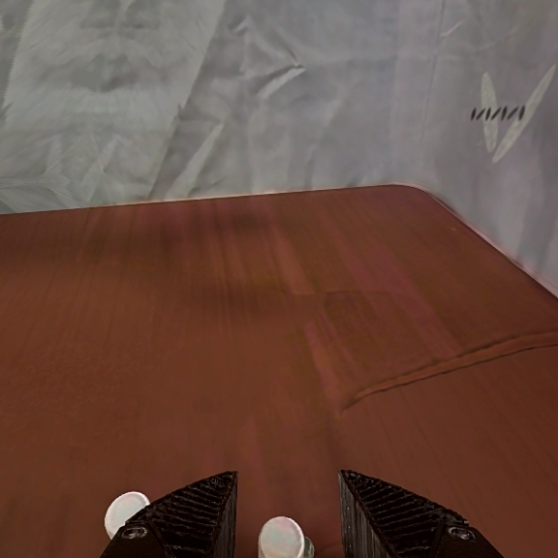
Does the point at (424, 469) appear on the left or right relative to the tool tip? right
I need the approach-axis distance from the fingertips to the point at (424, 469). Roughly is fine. 0.08m
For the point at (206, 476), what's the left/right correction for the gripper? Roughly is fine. 0.04m left
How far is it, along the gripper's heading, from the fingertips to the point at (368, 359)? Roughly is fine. 0.14m
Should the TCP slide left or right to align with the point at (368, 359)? right
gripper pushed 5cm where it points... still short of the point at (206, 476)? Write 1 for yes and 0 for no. 1
